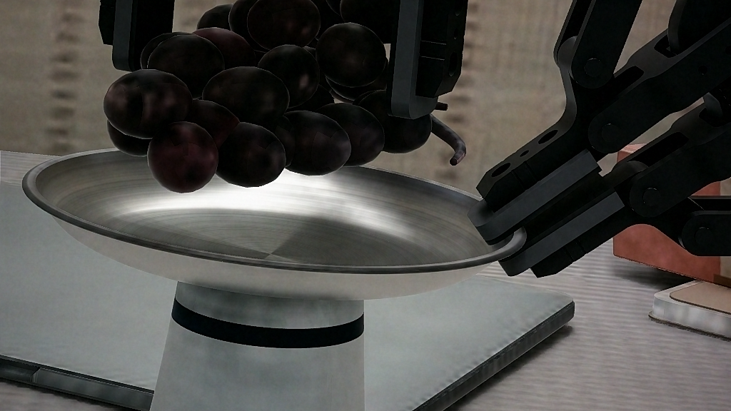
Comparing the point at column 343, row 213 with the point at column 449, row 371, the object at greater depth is the point at column 449, row 371.
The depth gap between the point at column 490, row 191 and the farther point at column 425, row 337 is 19.3 centimetres.
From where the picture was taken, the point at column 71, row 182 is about 65.3 centimetres away.
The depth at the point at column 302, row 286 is 57.6 centimetres.
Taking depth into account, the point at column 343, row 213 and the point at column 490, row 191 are 6.6 centimetres apart.
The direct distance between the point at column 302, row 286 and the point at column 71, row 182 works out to 10.6 centimetres.
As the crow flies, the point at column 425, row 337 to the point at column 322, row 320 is 21.0 centimetres.
